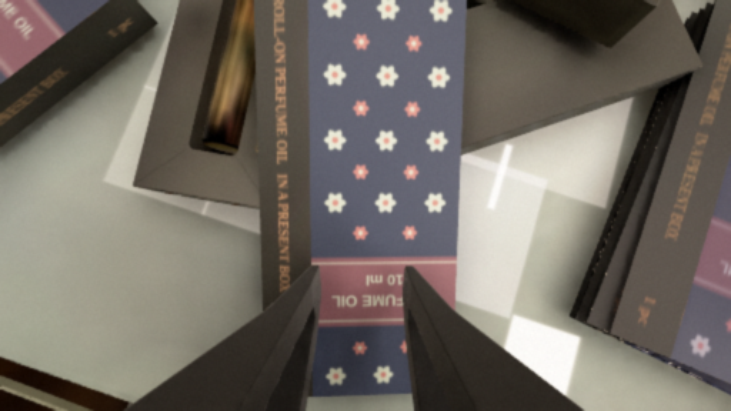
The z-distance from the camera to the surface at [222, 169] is 12.5 cm.
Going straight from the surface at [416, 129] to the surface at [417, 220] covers 3.6 cm.
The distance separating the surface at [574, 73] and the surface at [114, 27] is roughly 20.6 cm.
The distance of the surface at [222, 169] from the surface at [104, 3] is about 8.7 cm.
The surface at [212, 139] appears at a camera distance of 12.7 cm.
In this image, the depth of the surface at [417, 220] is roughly 12.4 cm.
